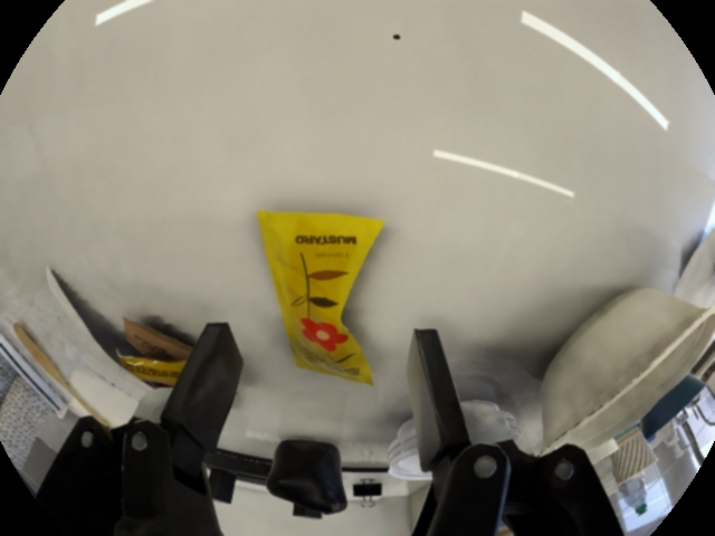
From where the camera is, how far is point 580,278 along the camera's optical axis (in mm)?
98

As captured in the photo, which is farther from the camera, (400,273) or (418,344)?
(400,273)

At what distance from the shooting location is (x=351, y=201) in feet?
0.266

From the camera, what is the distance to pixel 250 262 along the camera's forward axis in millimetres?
93

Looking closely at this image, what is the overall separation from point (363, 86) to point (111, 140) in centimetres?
9.2

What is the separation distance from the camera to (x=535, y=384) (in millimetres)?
145

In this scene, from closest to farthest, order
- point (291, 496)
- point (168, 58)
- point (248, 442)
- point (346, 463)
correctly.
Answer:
point (168, 58) → point (291, 496) → point (248, 442) → point (346, 463)

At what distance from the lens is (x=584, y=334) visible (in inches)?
4.07

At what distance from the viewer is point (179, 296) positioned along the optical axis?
10.1 centimetres

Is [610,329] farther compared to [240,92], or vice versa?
[610,329]

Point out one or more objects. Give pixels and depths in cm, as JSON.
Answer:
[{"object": "yellow packet", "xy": [315, 278], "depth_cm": 8.6}, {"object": "white bowl", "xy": [639, 324], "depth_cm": 7.4}]

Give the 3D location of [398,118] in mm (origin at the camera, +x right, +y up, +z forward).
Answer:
(11, 41, 67)

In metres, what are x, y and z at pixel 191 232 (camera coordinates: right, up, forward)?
(-0.060, 0.013, 0.085)

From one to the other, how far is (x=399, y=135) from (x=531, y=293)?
3.36 inches

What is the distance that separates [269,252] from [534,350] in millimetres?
140

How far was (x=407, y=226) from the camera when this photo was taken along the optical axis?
85 millimetres

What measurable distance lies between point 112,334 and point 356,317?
0.514 feet

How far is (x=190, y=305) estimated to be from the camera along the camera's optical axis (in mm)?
104
